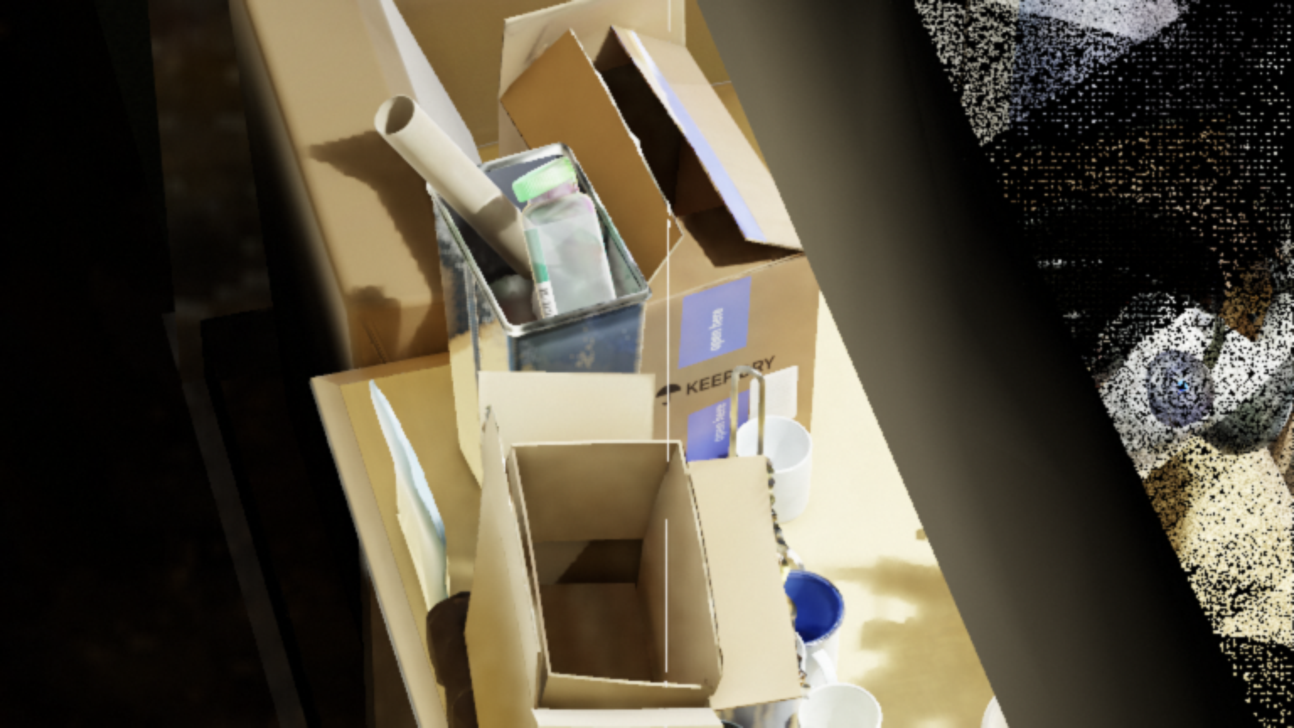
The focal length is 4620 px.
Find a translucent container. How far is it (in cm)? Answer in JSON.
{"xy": [548, 214], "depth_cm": 431.8}
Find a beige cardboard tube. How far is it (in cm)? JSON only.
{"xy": [470, 199], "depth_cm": 437.1}
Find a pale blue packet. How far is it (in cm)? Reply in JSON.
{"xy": [411, 487], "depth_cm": 434.4}
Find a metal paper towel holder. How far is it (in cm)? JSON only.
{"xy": [760, 450], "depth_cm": 437.1}
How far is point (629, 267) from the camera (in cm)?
434.0
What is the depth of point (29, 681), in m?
5.48
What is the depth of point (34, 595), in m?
5.58
